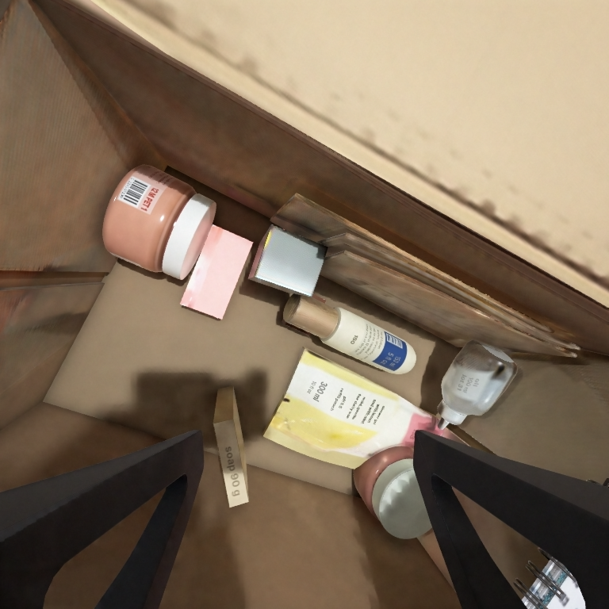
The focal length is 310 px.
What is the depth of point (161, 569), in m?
0.076
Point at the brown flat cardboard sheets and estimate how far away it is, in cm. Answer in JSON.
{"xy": [390, 284], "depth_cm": 27.3}
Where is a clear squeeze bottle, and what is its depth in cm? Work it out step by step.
Location: (483, 380)
Edges: (455, 412), (496, 349)
Size in the image = √((496 − 455)² + (412 − 349)²) = 75 px
Real size ≈ 8.7 cm
Distance from the camera = focal length × real size ÷ size in the image = 310 × 8.7 ÷ 75 = 36.0 cm
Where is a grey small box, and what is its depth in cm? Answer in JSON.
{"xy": [304, 257], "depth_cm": 26.2}
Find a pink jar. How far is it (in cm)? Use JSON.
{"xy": [128, 212], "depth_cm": 25.0}
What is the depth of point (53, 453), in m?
0.265
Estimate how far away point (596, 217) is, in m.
0.179
